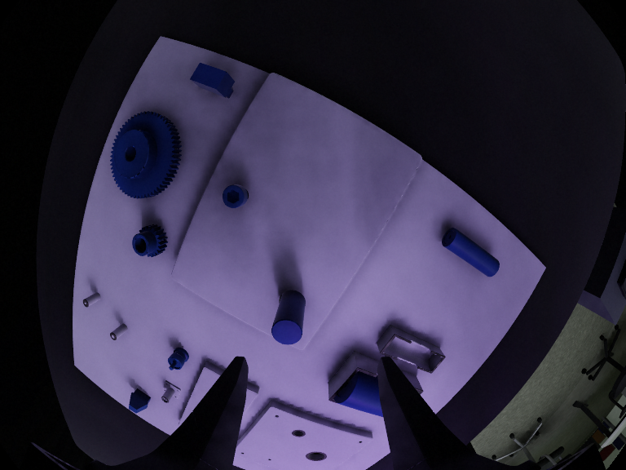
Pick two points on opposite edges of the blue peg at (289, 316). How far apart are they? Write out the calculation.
Real size ≈ 1.5 cm
Edge pixels: (275, 315), (304, 319)
Apparent size = √((304 − 275)² + (319 − 315)²) = 29 px
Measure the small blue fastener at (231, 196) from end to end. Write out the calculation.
Real size ≈ 1.4 cm
Edge pixels: (222, 196), (248, 196)
Apparent size = 248 − 222 = 26 px
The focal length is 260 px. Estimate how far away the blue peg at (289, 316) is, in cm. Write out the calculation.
Distance = focal length × real size ÷ apparent size = 260 × 1.5 ÷ 29 = 13.4 cm
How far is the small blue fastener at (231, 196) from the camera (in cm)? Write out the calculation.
Distance = focal length × real size ÷ apparent size = 260 × 1.4 ÷ 26 = 14.0 cm
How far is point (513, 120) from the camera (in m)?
0.15
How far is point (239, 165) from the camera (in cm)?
14.4
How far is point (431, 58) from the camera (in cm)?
14.5
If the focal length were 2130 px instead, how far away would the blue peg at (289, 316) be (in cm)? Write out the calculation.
Distance = focal length × real size ÷ apparent size = 2130 × 1.5 ÷ 29 = 110.2 cm
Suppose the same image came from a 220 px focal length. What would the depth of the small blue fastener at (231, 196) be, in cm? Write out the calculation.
Distance = focal length × real size ÷ apparent size = 220 × 1.4 ÷ 26 = 11.8 cm
